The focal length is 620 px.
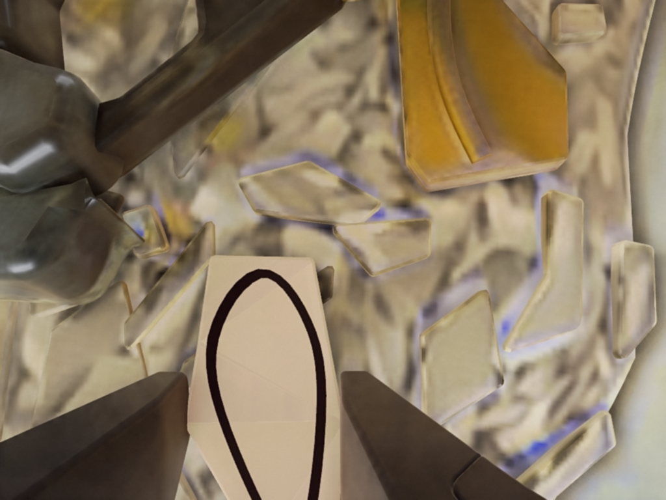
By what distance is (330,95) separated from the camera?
0.366 ft

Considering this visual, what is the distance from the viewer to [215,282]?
93 mm

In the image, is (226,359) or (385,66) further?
(385,66)

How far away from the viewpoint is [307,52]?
113mm

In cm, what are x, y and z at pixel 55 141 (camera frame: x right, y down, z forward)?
(-3.6, -1.4, 7.9)

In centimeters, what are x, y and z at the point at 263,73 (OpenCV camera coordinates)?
(-1.3, -3.2, 11.1)

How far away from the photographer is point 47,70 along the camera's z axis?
0.269 feet

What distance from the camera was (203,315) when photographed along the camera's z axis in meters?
0.093

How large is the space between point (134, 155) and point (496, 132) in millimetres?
57

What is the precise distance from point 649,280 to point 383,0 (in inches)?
2.68

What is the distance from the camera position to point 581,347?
0.318 ft

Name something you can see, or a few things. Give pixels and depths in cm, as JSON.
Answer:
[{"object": "yellow shard", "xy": [454, 105], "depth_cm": 10.0}, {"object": "beige chip", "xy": [454, 374], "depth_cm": 9.7}]

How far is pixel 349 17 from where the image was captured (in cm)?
11.5

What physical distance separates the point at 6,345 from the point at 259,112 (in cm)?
5.9

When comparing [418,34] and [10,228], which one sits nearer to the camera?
[10,228]

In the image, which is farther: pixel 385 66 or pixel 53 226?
pixel 385 66

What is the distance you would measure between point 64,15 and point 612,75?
4.03 inches

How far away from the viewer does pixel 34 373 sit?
4.16 inches
